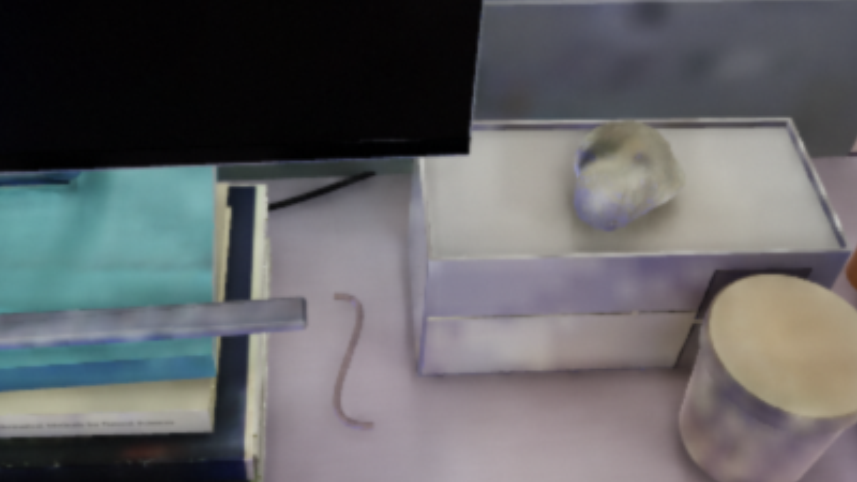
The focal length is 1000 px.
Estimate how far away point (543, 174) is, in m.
0.62
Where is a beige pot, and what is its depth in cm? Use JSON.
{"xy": [785, 375], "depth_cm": 53.4}
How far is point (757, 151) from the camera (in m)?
0.64
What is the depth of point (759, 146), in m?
0.65
